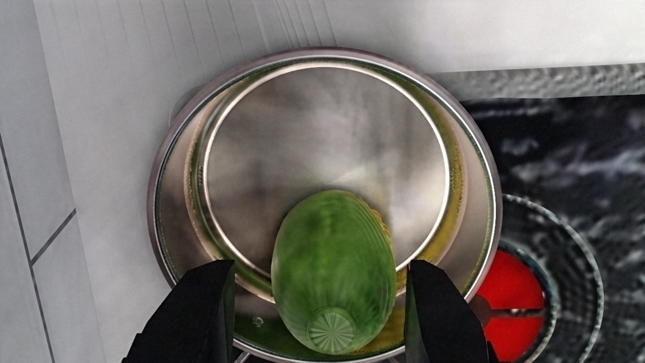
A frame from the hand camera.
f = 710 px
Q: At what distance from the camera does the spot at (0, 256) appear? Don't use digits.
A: One hundred eighty-three millimetres
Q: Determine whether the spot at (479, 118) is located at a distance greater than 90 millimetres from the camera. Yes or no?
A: Yes
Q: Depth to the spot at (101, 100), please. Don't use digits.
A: Two hundred eighteen millimetres
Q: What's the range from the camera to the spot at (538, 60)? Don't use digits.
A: Two hundred eight millimetres
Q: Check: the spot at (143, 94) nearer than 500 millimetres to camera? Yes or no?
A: Yes
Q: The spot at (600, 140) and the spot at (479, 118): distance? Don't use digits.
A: Thirty-seven millimetres
